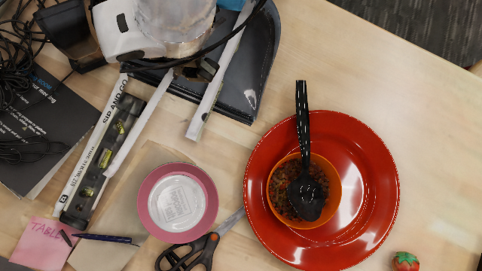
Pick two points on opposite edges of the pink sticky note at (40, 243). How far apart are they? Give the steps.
Actual size ≈ 7.6 cm
Edges: (22, 234), (66, 257)
Size in pixels = √((66 − 22)² + (257 − 234)²) = 50 px
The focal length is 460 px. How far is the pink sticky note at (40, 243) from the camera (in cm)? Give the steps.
Depth = focal length × actual size / size in pixels = 460 × 7.6 / 50 = 69.9 cm
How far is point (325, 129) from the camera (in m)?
0.75
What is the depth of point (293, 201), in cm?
69.5
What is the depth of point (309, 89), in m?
0.77
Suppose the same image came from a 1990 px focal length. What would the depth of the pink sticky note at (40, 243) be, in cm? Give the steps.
Depth = focal length × actual size / size in pixels = 1990 × 7.6 / 50 = 302.5 cm
